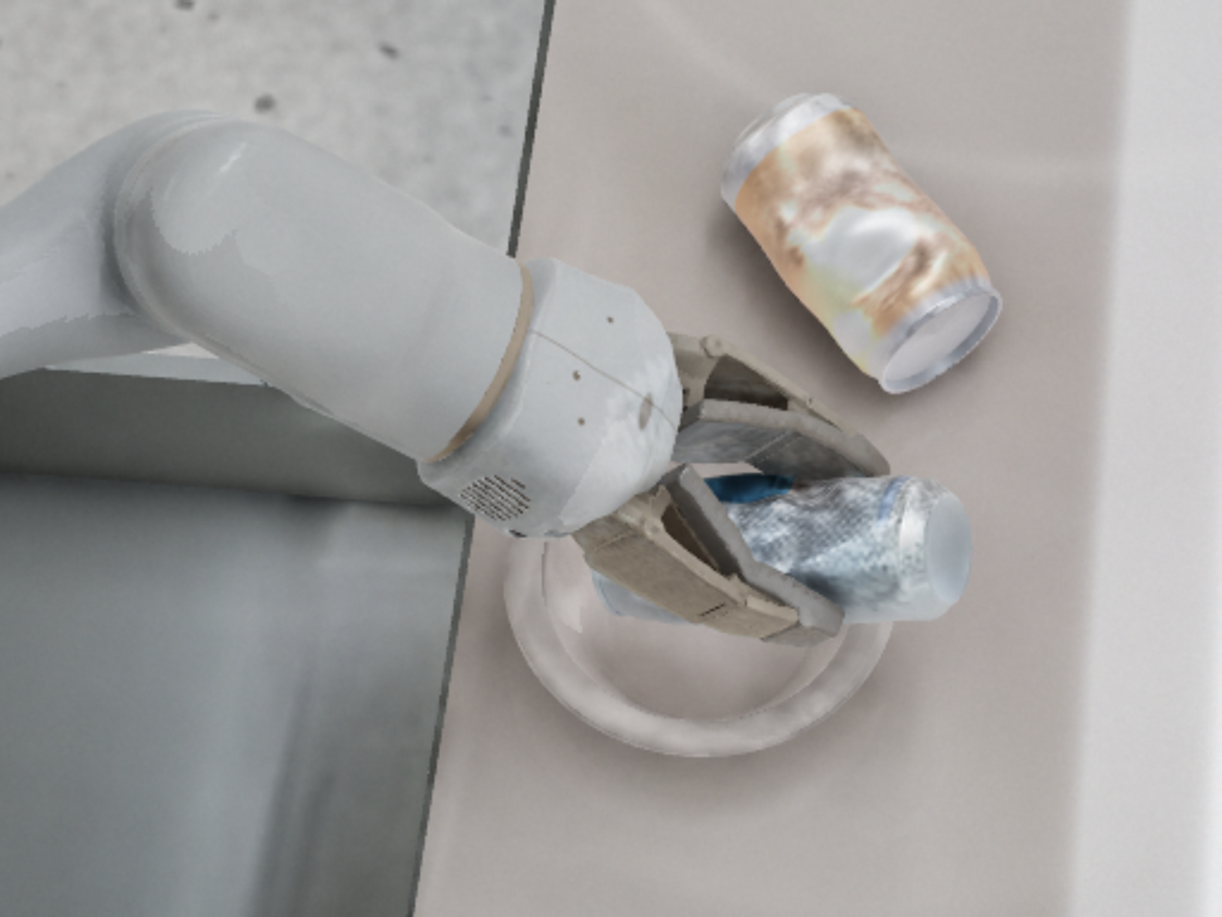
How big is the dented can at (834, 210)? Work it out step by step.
Actual span ≈ 12.1 cm
Endpoints: (756, 117), (959, 360)
Span in pixels = √((959 - 756)² + (360 - 117)²) = 317 px
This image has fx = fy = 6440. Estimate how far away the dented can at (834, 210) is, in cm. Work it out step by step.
Distance from the camera = focal length · actual span / span in pixels = 6440 · 12.1 / 317 = 245.8 cm
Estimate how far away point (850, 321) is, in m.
2.414
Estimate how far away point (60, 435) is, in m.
3.192
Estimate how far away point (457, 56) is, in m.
3.514
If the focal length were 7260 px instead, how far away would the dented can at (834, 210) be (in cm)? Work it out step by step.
Distance from the camera = focal length · actual span / span in pixels = 7260 · 12.1 / 317 = 277.1 cm
